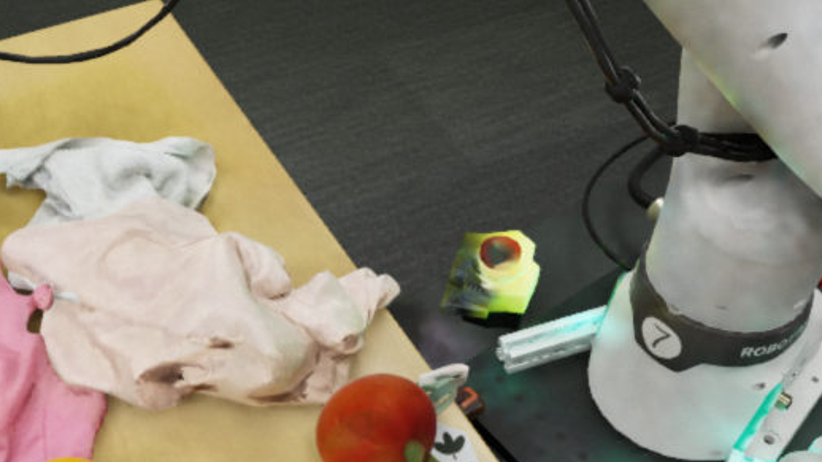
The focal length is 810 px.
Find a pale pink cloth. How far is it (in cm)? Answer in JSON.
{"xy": [164, 288], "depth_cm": 59.9}
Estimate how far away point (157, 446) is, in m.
0.596
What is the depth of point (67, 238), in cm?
65.1
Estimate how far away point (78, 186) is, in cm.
73.8
